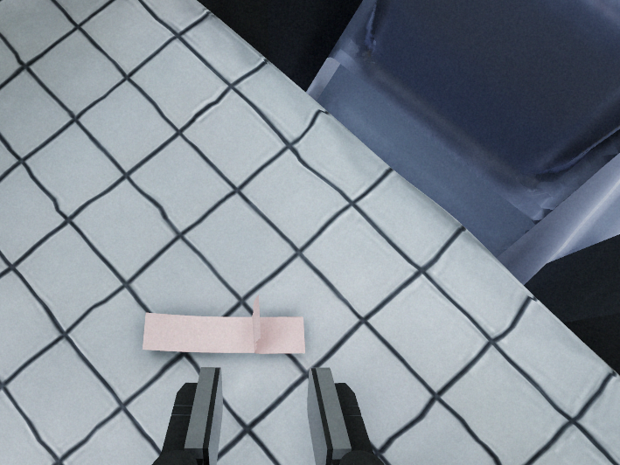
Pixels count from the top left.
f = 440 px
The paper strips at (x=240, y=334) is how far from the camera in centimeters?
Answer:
approx. 20.4 cm
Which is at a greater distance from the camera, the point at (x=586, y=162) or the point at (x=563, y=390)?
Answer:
the point at (x=586, y=162)
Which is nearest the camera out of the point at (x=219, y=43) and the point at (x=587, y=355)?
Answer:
the point at (x=587, y=355)
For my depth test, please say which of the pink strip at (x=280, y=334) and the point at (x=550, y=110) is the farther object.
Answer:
the point at (x=550, y=110)
